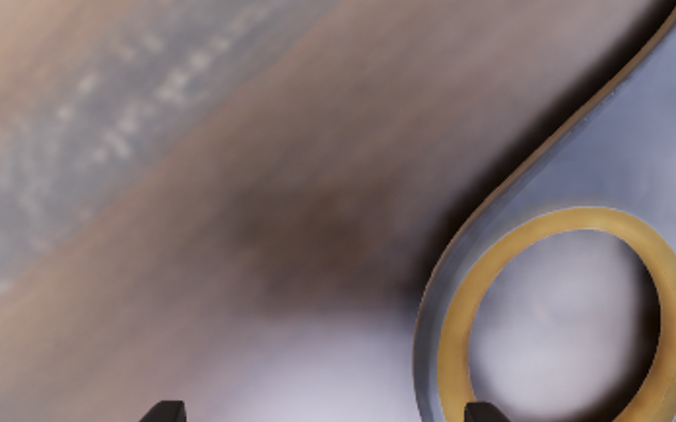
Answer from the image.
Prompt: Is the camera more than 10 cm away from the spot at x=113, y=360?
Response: Yes.

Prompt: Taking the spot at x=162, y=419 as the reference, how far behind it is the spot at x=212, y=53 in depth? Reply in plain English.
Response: Approximately 4.5 cm.

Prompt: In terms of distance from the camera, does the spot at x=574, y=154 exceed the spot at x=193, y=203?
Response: No.

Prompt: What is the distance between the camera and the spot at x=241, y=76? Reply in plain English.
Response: It's 14.8 cm away.

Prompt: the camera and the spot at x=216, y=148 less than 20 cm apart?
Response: Yes.

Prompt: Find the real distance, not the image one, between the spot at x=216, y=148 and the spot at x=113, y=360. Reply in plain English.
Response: That's roughly 4.2 cm.

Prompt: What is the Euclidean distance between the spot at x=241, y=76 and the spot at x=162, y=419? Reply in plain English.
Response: Roughly 6.3 cm in a straight line.

